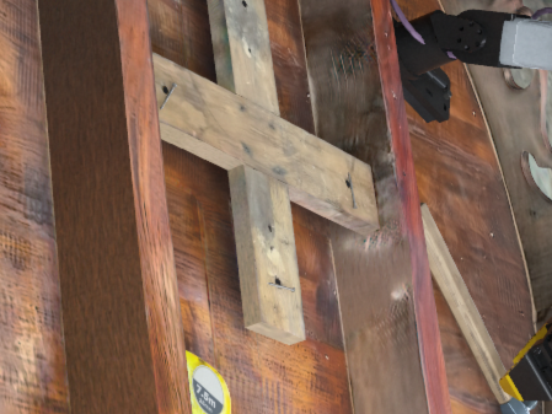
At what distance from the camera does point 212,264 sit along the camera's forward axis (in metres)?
2.398

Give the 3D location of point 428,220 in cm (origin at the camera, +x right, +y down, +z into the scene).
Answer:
(17.1, 1.5, 276.4)

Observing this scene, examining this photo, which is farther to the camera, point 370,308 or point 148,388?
point 370,308

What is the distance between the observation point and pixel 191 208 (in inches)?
94.48

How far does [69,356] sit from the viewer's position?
2147 millimetres

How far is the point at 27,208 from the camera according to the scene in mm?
2174

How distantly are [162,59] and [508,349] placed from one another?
744 millimetres

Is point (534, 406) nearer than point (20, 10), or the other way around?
point (20, 10)

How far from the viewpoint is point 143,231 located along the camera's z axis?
215.3 centimetres

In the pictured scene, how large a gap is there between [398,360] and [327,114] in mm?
301

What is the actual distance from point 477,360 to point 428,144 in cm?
27.0

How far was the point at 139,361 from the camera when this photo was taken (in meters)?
2.103

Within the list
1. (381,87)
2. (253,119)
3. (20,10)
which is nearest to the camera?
(20,10)

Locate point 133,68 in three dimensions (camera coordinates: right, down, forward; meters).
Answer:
(-0.129, -0.126, 2.226)

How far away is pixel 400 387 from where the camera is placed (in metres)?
2.512

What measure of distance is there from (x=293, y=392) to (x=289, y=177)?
21.5 centimetres

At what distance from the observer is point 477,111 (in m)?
3.026
